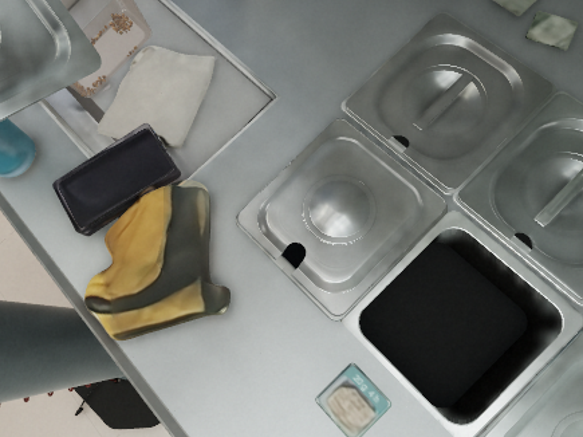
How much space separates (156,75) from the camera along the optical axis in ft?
1.62

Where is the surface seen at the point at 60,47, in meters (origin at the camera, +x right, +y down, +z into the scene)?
(-0.192, -0.140, 0.308)

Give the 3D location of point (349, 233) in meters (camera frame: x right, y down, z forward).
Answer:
(0.058, 0.017, 0.384)

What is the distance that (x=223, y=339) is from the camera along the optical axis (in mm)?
375

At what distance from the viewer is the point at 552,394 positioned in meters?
0.35

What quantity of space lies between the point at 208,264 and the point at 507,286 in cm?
32.4

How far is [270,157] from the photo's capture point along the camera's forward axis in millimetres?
434

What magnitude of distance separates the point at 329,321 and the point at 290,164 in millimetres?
177

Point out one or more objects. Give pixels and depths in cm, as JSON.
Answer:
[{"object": "pan lid", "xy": [582, 189], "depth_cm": 41.5}]

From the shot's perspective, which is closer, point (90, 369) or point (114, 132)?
point (114, 132)

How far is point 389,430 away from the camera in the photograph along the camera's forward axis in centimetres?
34.0

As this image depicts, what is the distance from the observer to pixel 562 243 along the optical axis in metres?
0.39

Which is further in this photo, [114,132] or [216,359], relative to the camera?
[114,132]

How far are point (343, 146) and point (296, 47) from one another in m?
0.15

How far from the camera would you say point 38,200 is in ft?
1.43

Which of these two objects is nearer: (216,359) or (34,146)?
(216,359)

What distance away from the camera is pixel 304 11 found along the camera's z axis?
49.1 cm

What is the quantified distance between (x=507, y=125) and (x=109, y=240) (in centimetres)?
45.2
